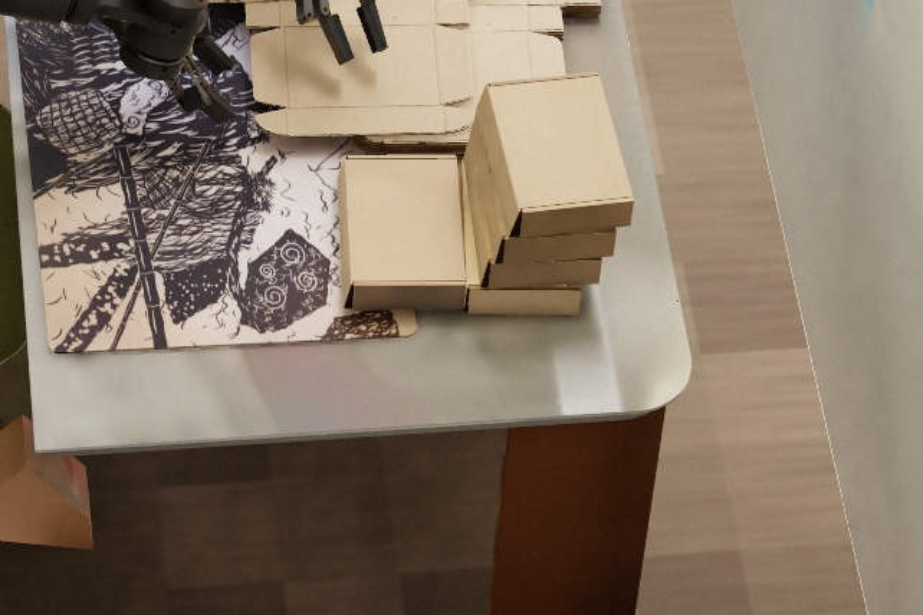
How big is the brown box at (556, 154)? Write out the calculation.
Actual size: about 13.7 cm
Edge pixels: (491, 171), (616, 140)
Apparent size = sqrt((616 - 491)^2 + (171 - 140)^2) = 129 px
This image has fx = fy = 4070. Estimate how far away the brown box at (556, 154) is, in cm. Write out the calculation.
Distance from the camera = focal length * actual size / apparent size = 4070 * 13.7 / 129 = 432.2 cm
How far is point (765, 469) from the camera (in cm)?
519.4
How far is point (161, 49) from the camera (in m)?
4.05
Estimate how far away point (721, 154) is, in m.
5.53
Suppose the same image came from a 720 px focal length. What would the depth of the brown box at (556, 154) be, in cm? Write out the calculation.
Distance from the camera = focal length * actual size / apparent size = 720 * 13.7 / 129 = 76.5 cm
